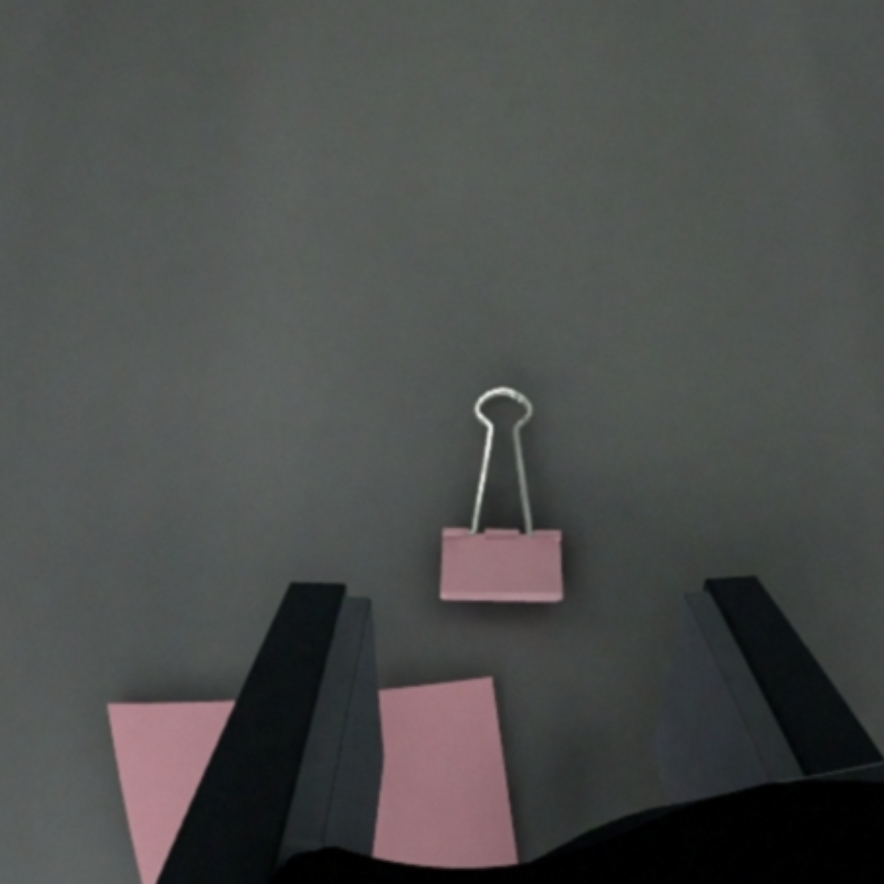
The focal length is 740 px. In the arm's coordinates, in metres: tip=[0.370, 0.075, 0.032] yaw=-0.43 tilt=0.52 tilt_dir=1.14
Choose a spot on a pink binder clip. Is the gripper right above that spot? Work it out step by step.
Pink binder clip: at (478, 577)
Where the gripper would land: (504, 641)
Offset right in the image ≈ -0.005 m
Offset up in the image ≈ 0.012 m
Image right, in the arm's axes = (cos(yaw), sin(yaw)) = (cos(-0.43), sin(-0.43)) = (0.909, -0.417)
Image up, in the arm's axes = (-sin(yaw), cos(yaw)) = (0.417, 0.909)
Move = offset right * image right + offset up * image up = -0.005 * (0.909, -0.417) + 0.012 * (0.417, 0.909) = (0.000, 0.013) m
Goal = tip + move = (0.370, 0.075) + (0.000, 0.013) = (0.370, 0.088) m
Distance to move = sqrt(0.000^2 + 0.013^2) = 0.013 m
Lined up (within 0.02 m)? 0.013 < 0.02, so yes
